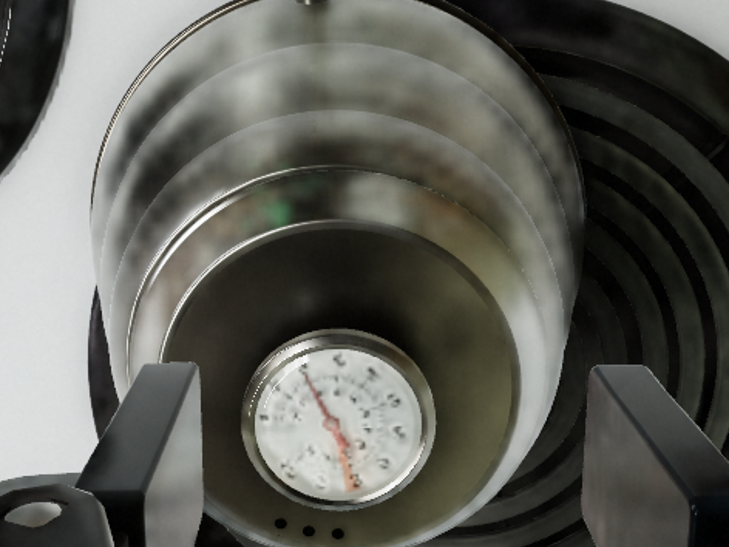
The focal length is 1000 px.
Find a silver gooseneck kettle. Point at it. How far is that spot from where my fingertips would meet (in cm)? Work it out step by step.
Where the fingertips would meet: at (390, 427), depth ≈ 13.4 cm
Silver gooseneck kettle: at (200, 135), depth ≈ 21.8 cm
Forward = object depth - fingertip depth = 21.8 - 13.4 = 8.4 cm
Right of the fingertips ≈ -3.7 cm
Down from the fingertips ≈ -4.8 cm
Distance = sqrt(forward^2 + right^2 + down^2) = sqrt(8.4^2 + (-3.7)^2 + (-4.8)^2) = 10.4 cm
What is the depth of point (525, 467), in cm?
32.1
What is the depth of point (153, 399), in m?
0.116
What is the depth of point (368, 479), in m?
0.183
